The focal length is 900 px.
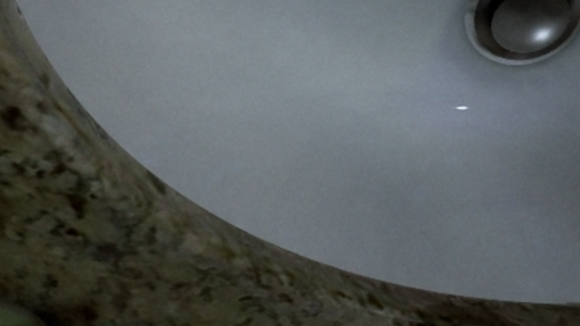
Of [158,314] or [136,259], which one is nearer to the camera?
[136,259]

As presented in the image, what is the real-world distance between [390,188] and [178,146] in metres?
0.114

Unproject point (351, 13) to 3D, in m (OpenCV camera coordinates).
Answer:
(0.028, -0.070, 0.423)

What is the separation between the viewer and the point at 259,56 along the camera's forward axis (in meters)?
0.406

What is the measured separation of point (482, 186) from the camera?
1.448 feet

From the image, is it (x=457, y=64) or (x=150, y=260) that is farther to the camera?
(x=457, y=64)

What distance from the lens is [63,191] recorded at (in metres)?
0.293

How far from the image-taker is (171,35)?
37.0 centimetres

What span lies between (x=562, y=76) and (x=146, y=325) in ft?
0.820

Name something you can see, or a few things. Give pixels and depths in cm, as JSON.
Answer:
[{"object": "sink drain stopper", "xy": [522, 7], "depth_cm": 42.2}]

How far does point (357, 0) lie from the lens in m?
0.419

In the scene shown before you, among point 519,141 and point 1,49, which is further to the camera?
point 519,141

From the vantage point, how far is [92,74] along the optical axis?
330 mm

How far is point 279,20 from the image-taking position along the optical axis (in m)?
0.407

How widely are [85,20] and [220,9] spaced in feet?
0.241

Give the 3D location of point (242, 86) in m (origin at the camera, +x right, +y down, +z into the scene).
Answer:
(-0.021, -0.034, 0.399)

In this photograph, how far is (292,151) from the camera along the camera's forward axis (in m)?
0.406

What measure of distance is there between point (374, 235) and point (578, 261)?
93mm
